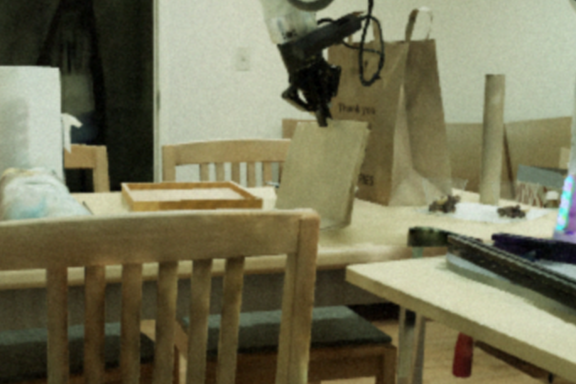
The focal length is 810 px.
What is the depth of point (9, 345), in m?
1.832
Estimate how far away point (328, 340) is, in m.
1.871
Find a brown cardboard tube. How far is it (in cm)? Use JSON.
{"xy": [495, 124], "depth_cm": 173.6}
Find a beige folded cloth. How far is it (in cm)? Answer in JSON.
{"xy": [326, 171], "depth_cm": 151.7}
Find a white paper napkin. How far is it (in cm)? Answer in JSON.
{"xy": [490, 215], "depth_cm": 161.6}
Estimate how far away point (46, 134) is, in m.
1.393
